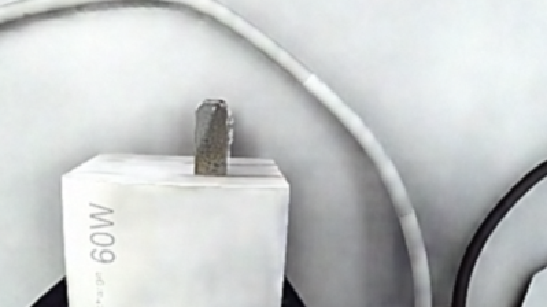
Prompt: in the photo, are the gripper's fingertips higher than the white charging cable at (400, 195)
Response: no

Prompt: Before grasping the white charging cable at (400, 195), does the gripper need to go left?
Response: no

